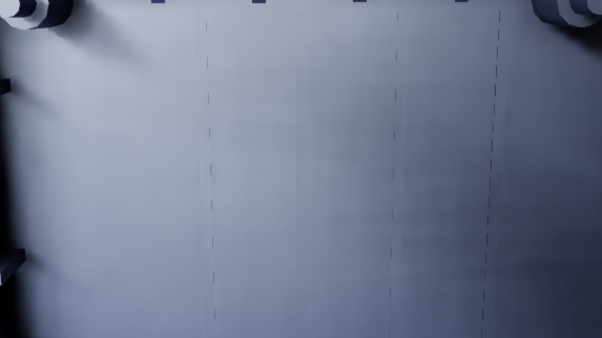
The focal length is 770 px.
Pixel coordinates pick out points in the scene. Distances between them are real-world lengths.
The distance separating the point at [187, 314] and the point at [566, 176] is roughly 5 cm.
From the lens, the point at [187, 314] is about 9 cm away.
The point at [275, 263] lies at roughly 9 cm from the camera.
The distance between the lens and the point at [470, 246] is 9 cm.
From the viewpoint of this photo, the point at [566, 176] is 8 cm away.
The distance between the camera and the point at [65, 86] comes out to 8 cm.
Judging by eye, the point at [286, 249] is 9 cm from the camera.
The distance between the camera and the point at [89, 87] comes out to 8 cm.
